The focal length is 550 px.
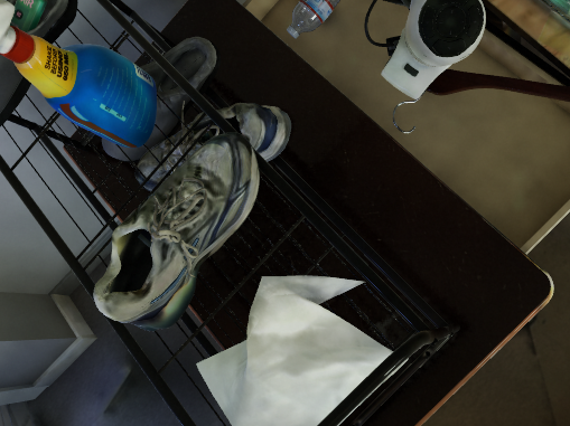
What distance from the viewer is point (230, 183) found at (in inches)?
26.27

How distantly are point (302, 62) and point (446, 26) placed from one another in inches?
19.70

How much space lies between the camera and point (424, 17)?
0.590 m

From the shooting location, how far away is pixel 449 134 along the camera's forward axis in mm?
1054

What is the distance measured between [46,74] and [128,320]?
28.8cm

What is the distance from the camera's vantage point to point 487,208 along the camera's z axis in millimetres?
1004

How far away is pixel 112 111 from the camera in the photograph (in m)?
0.707

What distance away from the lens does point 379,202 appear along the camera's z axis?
959mm

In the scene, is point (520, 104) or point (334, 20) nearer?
point (520, 104)

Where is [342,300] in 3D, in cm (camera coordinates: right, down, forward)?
(9.9, 15.1, 95.3)

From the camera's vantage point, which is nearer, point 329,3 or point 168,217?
point 168,217

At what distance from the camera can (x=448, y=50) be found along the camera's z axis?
60.1 centimetres

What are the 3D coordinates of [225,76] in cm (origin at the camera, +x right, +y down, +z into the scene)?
(-11.8, -27.3, 112.0)

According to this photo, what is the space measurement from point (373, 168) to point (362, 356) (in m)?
0.452

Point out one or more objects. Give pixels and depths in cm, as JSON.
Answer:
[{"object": "sneaker", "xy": [160, 293], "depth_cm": 64.8}, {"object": "blue spray bottle", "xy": [83, 69], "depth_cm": 65.1}]

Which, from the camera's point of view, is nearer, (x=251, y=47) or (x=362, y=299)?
(x=362, y=299)

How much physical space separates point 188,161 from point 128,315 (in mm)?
196

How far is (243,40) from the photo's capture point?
1.119m
